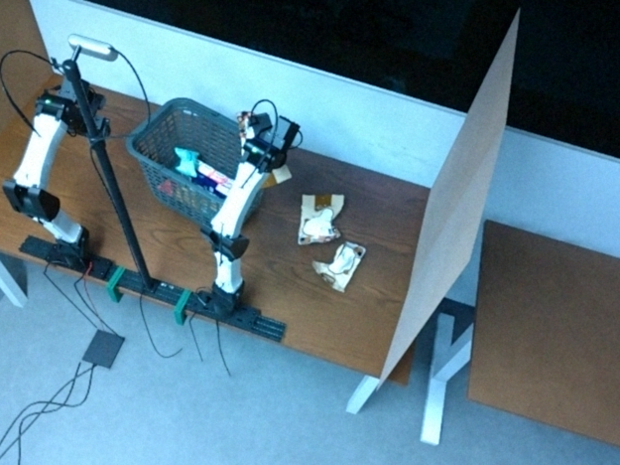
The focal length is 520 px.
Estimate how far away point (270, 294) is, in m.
1.715
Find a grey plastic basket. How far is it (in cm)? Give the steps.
Location: (232, 126)
Opposite edges: (159, 200), (211, 109)
Apparent size = √((211 - 159)² + (200 - 109)²) = 105 px
Actual size ≈ 36.3 cm
Distance from the camera = focal length · actual size / apparent size = 520 · 36.3 / 105 = 179.8 cm
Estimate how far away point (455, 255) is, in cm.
110.2
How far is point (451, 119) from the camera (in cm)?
176.3
